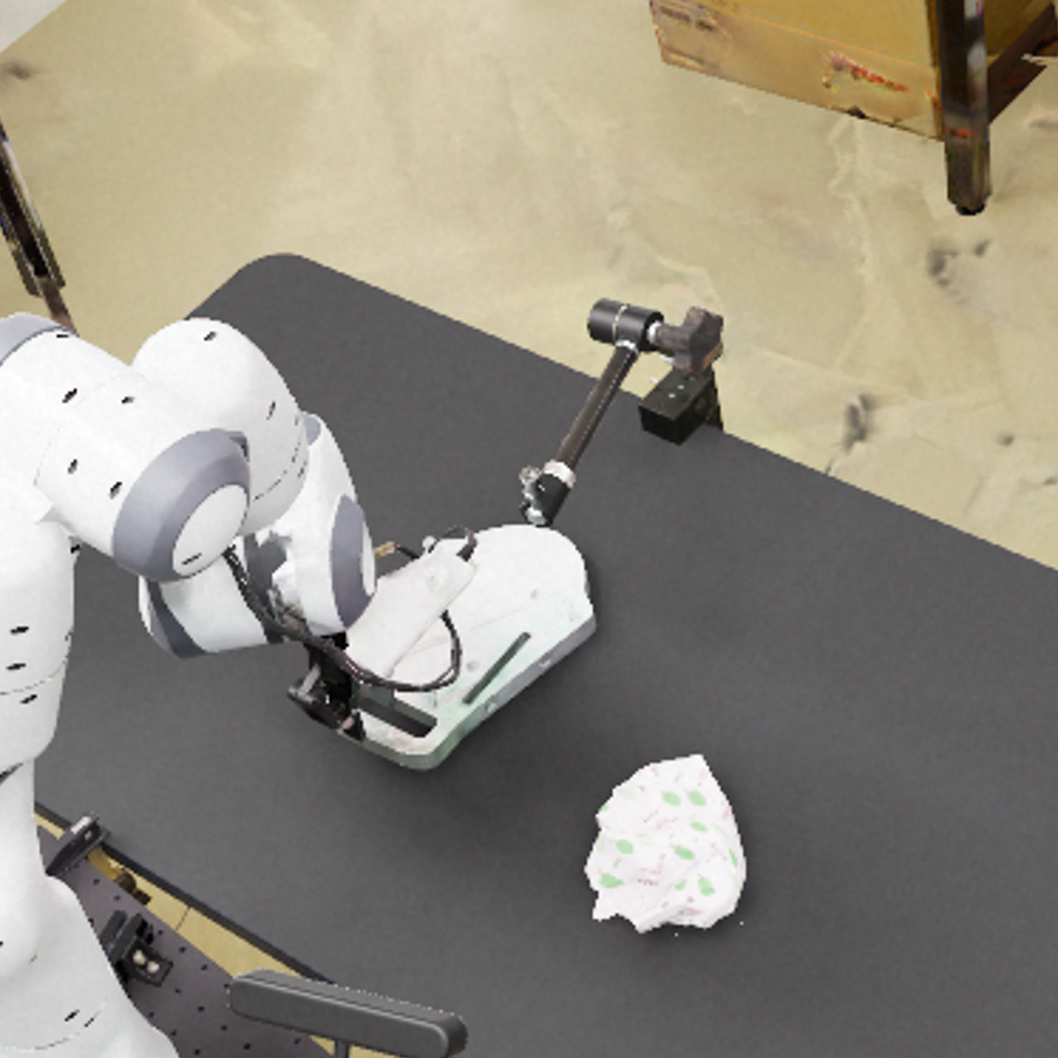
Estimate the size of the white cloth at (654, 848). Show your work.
Actual size: about 12.9 cm
Edge pixels: (587, 861), (737, 834)
Size in pixels = sqrt((737 - 587)^2 + (861 - 834)^2) = 152 px
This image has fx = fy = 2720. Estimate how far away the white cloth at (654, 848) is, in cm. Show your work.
Distance = focal length * actual size / size in pixels = 2720 * 12.9 / 152 = 230.8 cm
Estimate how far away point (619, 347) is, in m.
2.374
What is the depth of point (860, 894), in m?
2.222
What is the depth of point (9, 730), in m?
1.787
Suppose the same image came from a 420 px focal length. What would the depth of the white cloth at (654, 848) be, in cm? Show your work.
Distance = focal length * actual size / size in pixels = 420 * 12.9 / 152 = 35.6 cm
